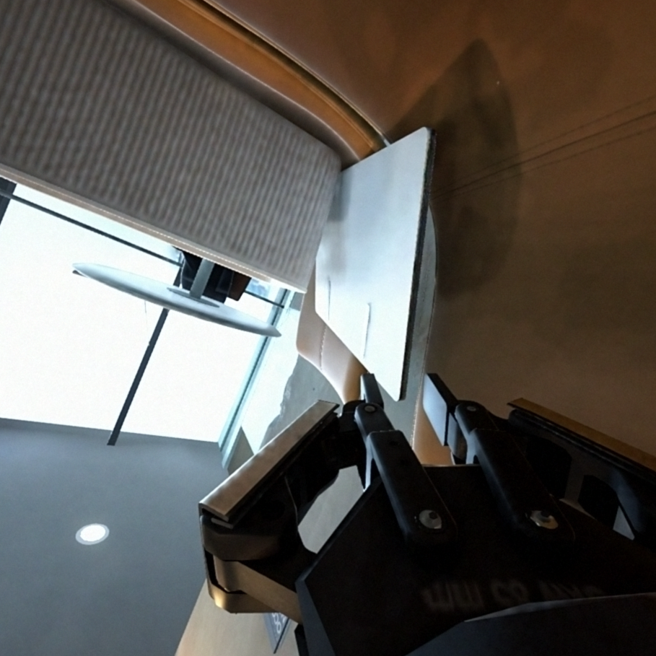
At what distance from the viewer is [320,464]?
11.6cm

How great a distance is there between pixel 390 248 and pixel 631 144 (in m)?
0.142

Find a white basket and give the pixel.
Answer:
[178, 183]

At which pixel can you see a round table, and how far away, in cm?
[128, 283], 111.0 cm

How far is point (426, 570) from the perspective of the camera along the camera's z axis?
60mm

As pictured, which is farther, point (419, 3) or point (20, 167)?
point (20, 167)

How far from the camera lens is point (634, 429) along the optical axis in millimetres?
137

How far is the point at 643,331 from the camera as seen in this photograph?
142 mm

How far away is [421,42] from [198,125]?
0.654 ft

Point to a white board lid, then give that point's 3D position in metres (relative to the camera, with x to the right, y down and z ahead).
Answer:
(388, 250), at (0.051, -0.063, 0.239)

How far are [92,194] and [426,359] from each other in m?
0.318

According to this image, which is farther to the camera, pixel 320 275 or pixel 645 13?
pixel 320 275

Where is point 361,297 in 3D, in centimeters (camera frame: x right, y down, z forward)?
(3.6, -3.1, 30.4)

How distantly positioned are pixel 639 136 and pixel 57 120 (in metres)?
0.388

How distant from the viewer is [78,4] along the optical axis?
24.0 cm

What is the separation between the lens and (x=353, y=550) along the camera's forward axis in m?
0.066

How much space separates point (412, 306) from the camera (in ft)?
0.704

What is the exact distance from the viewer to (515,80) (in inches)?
6.73

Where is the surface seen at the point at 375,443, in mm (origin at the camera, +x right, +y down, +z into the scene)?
(15, 36, 92)
